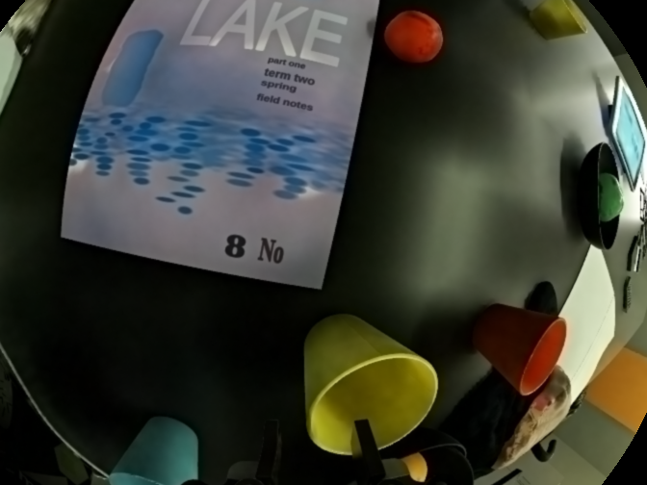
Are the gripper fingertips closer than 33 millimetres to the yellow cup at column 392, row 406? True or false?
false
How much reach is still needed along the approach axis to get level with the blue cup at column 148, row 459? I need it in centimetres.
Something like 0.5 centimetres.
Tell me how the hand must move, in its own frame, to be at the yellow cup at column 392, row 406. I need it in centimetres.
You'd move 5.3 centimetres to the right, 1.8 centimetres down and 3.5 centimetres forward.
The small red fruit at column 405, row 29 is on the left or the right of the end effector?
Right for the small red fruit at column 405, row 29.
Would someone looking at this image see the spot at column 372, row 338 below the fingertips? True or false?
False.
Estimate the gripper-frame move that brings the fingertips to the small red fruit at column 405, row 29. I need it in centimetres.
The hand-frame displacement from the fingertips to the small red fruit at column 405, row 29 is 6.7 centimetres to the right, 24.9 centimetres up and 5.4 centimetres forward.
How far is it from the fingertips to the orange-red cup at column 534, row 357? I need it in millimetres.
239 millimetres away.
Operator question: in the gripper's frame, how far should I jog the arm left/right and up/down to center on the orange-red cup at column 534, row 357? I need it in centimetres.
In the gripper's frame, pointing the fingers straight at the orange-red cup at column 534, row 357 calls for a shift of 22.9 centimetres to the right and 2.6 centimetres down.
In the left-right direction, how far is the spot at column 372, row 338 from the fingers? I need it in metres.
It's 0.031 metres to the right.
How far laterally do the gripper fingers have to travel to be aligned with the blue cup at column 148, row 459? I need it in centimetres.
Close to 12.5 centimetres to the left.
